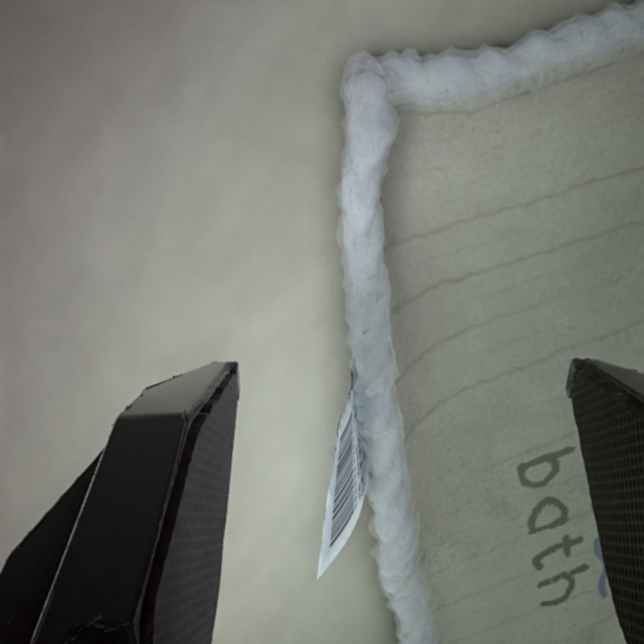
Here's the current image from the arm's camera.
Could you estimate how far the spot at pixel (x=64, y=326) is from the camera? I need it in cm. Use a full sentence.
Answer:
From the lens, the spot at pixel (x=64, y=326) is about 15.1 cm away.
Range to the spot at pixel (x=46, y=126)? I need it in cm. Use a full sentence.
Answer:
The camera sees the spot at pixel (x=46, y=126) at a depth of 13.8 cm.
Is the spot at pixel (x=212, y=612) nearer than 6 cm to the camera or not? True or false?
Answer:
false
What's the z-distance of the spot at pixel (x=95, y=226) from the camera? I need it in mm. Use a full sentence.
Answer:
Looking through the camera, the spot at pixel (x=95, y=226) is about 146 mm away.
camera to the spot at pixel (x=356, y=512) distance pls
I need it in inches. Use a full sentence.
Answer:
The estimated depth of the spot at pixel (x=356, y=512) from the camera is 6.0 in.
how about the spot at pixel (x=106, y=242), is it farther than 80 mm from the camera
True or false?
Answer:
true
